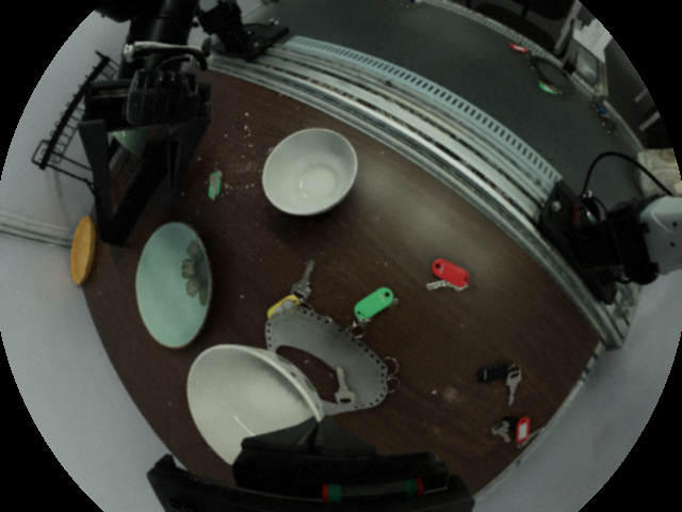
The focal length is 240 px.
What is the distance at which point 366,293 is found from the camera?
280mm

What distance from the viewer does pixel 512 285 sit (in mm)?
251

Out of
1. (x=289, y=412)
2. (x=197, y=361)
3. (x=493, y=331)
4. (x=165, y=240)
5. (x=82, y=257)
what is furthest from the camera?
(x=82, y=257)

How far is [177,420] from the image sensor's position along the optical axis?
0.30 m

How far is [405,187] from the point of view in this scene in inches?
11.42

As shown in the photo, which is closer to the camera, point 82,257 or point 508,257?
point 508,257

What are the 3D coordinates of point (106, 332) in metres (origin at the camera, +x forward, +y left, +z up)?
(0.356, 0.560, -0.182)

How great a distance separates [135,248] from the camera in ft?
1.18

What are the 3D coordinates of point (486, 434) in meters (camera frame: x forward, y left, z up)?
(0.224, -0.201, -0.246)

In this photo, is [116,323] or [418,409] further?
[116,323]

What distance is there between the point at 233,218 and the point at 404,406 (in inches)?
13.61

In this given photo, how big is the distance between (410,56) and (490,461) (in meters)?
0.68

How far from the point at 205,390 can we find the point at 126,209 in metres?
0.37

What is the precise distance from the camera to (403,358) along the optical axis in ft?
0.86

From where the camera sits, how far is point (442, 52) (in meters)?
0.31

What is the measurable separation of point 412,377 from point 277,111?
0.44 m

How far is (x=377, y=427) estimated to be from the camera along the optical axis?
0.828 ft
